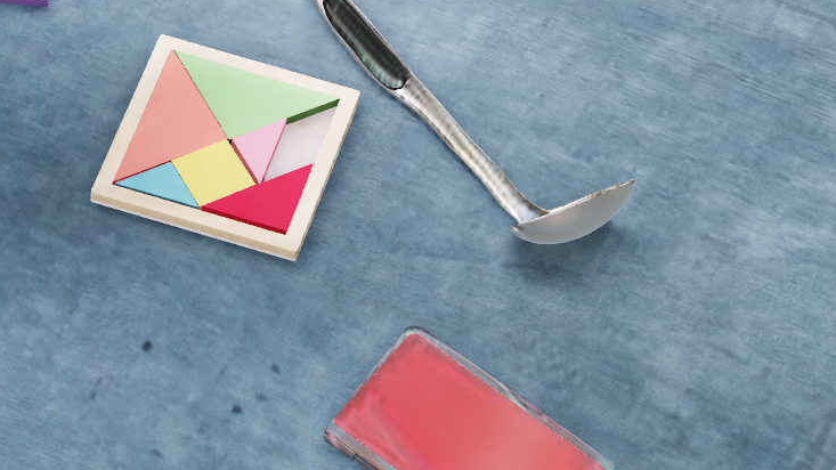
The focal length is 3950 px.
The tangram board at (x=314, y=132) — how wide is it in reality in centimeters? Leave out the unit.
12

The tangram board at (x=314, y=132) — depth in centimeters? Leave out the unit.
214

